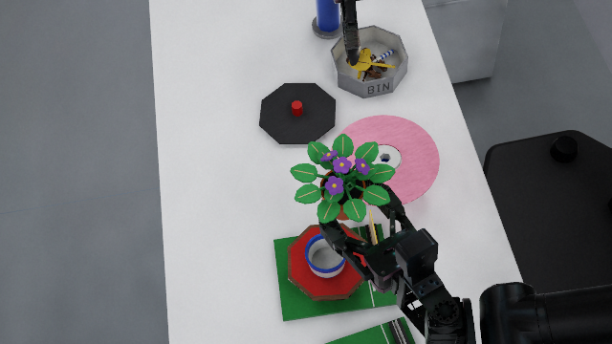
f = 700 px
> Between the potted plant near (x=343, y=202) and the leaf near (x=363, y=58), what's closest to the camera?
potted plant
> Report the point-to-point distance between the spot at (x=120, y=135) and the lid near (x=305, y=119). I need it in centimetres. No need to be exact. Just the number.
120
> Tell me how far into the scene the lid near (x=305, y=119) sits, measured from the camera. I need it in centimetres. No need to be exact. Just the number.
137
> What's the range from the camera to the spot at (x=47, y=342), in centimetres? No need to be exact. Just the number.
202
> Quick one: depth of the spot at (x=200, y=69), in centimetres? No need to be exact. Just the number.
148
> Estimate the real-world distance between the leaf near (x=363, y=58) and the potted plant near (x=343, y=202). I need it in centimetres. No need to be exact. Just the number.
46
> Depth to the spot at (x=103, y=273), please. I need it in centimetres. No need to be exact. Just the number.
212
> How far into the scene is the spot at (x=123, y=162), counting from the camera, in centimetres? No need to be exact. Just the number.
233
